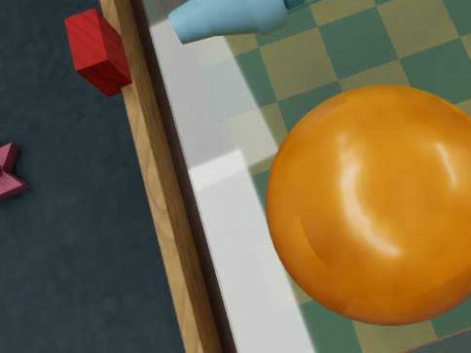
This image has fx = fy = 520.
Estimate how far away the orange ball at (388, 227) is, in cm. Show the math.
Real size ≈ 7.1 cm
Edges: (388, 84), (388, 325)
Apparent size = 325 − 84 = 241 px
Depth = focal length × real size ÷ apparent size = 520 × 7.1 ÷ 241 = 15.3 cm
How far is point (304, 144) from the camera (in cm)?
15.4
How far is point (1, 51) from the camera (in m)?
0.360
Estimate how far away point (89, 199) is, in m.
0.324
